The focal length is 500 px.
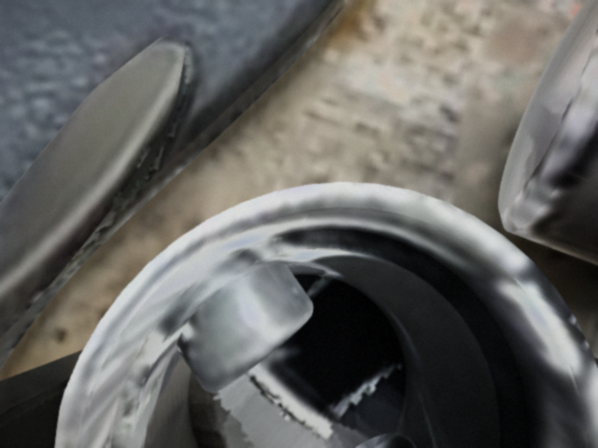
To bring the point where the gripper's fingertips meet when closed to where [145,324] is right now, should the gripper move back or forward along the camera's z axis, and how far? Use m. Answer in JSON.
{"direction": "back", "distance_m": 0.023}

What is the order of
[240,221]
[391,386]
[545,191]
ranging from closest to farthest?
[240,221], [545,191], [391,386]

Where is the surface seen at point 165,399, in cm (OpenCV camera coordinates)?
(-2.1, 2.8, 7.8)

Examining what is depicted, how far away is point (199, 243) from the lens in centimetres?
5.1

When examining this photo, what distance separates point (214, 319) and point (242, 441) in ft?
0.147

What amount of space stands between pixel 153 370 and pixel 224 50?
7.1 centimetres

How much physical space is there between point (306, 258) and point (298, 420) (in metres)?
0.045

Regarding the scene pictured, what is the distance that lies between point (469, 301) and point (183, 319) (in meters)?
0.036

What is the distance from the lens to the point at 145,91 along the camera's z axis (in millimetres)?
92

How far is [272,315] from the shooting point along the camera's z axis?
0.067 metres

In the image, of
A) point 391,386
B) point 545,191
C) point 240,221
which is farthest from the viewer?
point 391,386

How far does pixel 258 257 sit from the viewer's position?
62 millimetres

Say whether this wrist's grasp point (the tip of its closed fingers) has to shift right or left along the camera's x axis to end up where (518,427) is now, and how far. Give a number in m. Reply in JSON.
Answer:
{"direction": "right", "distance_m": 0.022}

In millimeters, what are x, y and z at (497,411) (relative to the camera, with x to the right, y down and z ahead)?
(24, 23, 61)

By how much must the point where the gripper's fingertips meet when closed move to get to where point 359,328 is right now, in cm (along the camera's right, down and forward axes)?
(0.8, -0.2, 2.2)

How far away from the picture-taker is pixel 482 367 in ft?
0.206

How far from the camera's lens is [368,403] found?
0.100 meters

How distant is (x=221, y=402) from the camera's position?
3.94 inches

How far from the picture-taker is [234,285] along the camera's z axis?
0.067 metres

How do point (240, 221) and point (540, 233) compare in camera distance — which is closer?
point (240, 221)

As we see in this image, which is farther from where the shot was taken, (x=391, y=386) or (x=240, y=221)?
(x=391, y=386)

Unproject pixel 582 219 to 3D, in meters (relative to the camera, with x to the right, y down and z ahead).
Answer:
(0.043, -0.001, 0.075)

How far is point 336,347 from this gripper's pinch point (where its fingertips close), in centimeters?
2.3

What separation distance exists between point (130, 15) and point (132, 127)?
1.46 inches

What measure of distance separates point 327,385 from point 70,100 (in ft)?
0.266

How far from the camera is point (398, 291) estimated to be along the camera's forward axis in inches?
3.06
